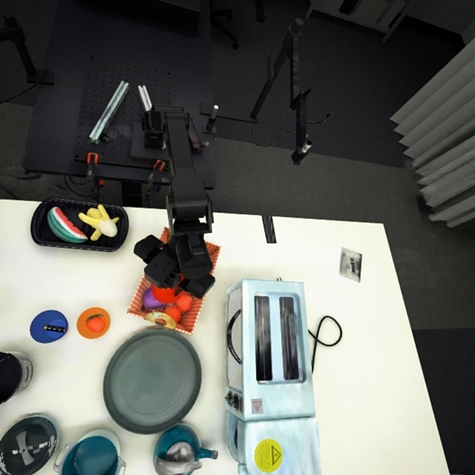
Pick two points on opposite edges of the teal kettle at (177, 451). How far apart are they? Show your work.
Physical span ≈ 12.2 cm
Edge pixels: (154, 466), (199, 439)
Apparent span = √((199 - 154)² + (466 - 439)²) = 52 px
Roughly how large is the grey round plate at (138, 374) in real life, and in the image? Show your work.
Physical span ≈ 25.1 cm
Edge pixels: (109, 360), (195, 403)
Apparent span = √((195 - 109)² + (403 - 360)²) = 96 px
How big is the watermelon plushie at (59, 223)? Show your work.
Physical span ≈ 12.2 cm
Edge pixels: (48, 212), (78, 243)
Apparent span = √((78 - 48)² + (243 - 212)²) = 43 px
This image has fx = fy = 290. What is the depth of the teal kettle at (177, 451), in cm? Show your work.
Distance = focal length · physical span / apparent span = 290 · 12.2 / 52 = 68.0 cm
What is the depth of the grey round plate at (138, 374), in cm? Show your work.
Distance = focal length · physical span / apparent span = 290 · 25.1 / 96 = 75.8 cm
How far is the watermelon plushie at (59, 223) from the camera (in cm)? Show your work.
Distance = focal length · physical span / apparent span = 290 · 12.2 / 43 = 82.3 cm
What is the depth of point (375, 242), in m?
1.190
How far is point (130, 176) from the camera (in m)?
0.961
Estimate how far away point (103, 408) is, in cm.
73.2
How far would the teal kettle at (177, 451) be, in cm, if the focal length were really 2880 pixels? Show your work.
Distance = focal length · physical span / apparent span = 2880 · 12.2 / 52 = 675.7 cm
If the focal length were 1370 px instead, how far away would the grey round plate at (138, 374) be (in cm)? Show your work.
Distance = focal length · physical span / apparent span = 1370 · 25.1 / 96 = 358.2 cm
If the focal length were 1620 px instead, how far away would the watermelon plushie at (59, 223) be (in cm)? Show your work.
Distance = focal length · physical span / apparent span = 1620 · 12.2 / 43 = 459.6 cm
